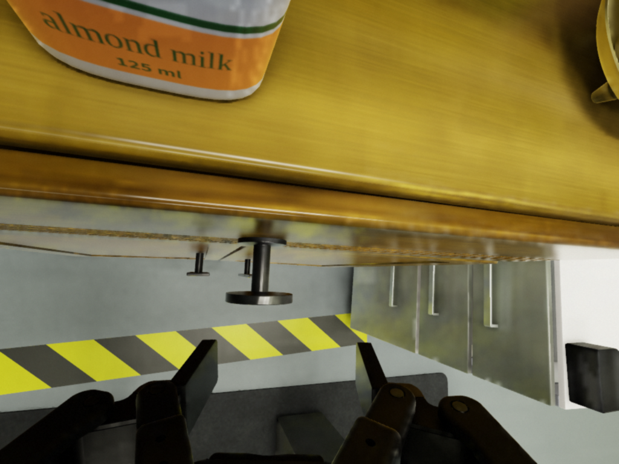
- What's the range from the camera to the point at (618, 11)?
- Around 19.2 cm.
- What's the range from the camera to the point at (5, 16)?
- Around 9.7 cm.
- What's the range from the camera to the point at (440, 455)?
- Around 9.5 cm.
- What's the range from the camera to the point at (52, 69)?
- Around 9.9 cm.
